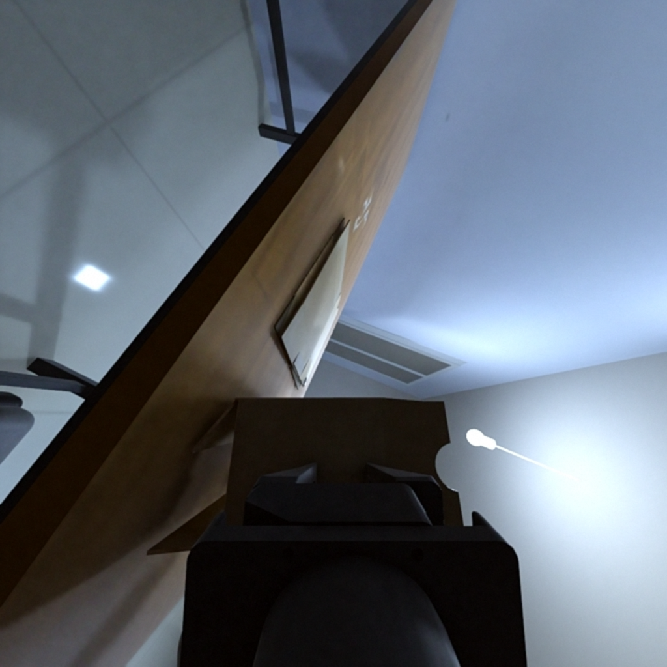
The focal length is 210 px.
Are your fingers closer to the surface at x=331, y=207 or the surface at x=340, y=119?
surface at x=331, y=207
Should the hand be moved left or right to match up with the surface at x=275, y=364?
left
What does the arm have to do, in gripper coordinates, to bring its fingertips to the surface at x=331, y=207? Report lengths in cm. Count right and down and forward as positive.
-0.8, -28.6, 9.1
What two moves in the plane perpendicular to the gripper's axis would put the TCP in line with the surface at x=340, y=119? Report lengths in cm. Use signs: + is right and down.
0.2, -34.8
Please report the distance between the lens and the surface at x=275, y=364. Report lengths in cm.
29.9
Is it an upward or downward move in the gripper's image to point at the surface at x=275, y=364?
up
